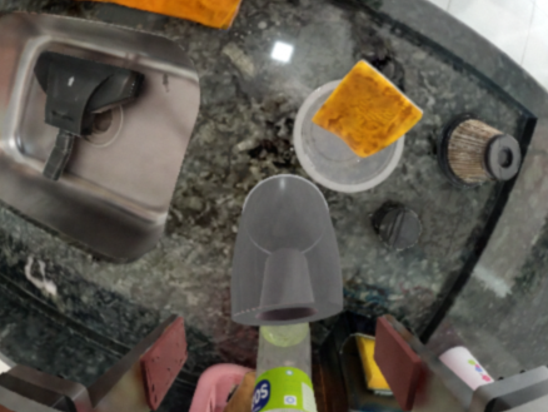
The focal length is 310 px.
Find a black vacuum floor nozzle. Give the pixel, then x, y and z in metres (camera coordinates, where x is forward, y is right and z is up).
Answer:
(78,78), at (0.426, -0.338, 0.222)

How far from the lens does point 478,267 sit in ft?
1.133

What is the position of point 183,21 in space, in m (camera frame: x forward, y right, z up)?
(0.304, -0.106, 0.214)

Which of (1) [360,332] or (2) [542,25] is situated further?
(2) [542,25]

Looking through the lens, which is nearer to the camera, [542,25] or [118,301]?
[118,301]

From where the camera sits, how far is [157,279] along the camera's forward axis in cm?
38.7

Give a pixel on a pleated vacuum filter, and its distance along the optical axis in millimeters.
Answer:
(484, 158), 262 millimeters

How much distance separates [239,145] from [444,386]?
12.22 inches

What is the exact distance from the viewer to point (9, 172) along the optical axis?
0.456m

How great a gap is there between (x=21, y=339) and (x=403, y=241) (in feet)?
1.861

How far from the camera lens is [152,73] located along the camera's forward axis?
0.470m

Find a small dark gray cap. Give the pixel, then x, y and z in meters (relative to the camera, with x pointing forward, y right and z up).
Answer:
[400,222], at (0.333, 0.146, -0.018)

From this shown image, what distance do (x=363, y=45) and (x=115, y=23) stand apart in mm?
301

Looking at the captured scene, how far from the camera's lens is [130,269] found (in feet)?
1.262

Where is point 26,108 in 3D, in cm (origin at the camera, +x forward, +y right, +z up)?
(48.4, -52.4, 21.0)

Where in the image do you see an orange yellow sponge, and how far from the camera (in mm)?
[384,114], 258 mm

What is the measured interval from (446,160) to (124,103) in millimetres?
508

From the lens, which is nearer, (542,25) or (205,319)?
(205,319)

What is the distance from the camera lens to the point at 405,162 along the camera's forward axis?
0.337 metres

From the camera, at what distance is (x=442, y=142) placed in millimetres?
323

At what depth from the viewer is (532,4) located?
98.2cm
